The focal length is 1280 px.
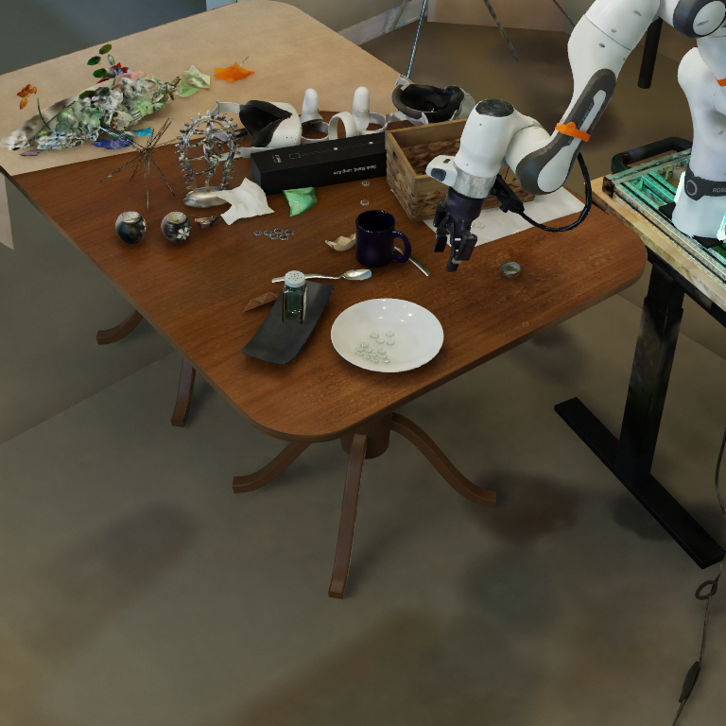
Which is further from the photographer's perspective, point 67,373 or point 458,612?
point 67,373

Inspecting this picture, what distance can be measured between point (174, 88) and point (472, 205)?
3.201 feet

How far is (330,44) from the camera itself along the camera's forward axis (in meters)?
3.421

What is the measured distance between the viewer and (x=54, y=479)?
3315 mm

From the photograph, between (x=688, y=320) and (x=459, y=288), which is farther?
(x=688, y=320)

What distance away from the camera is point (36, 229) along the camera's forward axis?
4142 millimetres

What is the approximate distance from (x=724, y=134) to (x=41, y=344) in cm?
204.3

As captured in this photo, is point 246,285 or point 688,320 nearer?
point 246,285

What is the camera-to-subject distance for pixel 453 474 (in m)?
3.175

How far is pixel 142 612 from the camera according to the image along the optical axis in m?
3.004

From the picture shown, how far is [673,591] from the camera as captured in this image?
10.035ft

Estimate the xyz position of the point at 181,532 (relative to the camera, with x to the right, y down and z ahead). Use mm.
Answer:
(-453, 422, 3185)

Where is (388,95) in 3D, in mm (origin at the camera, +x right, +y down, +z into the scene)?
(63, -673, 3224)

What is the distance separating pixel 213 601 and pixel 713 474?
52.62 inches

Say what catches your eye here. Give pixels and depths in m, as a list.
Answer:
- white vr controller [333,125]: 3.027 m
- multicoloured decorative mound [98,108]: 3.008 m
- dark blue cup [381,250]: 2.654 m
- black long box [287,160]: 2.875 m
- metal ornament [200,194]: 2.837 m
- white plate [418,343]: 2.491 m

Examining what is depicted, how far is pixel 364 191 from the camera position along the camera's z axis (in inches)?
114.31

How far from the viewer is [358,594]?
304.7 cm

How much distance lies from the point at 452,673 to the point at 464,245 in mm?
1011
